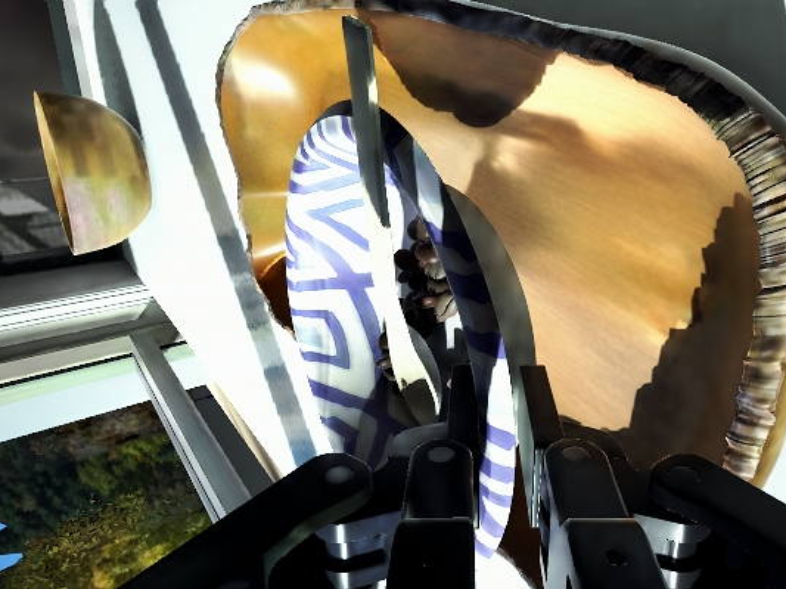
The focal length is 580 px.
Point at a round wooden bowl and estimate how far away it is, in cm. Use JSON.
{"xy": [115, 161], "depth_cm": 101.8}
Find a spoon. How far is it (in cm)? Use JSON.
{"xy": [372, 171], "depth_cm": 14.8}
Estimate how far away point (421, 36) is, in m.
0.295
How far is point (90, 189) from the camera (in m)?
0.993
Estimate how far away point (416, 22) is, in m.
0.279
